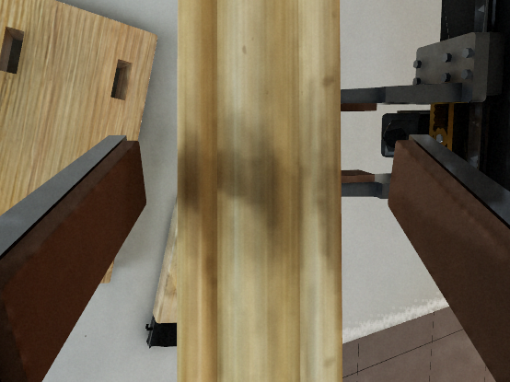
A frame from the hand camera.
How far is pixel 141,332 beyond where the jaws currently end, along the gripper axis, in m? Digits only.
0.228
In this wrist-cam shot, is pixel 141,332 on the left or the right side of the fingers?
left
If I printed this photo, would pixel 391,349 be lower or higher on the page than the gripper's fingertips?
lower
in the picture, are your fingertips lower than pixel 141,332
no
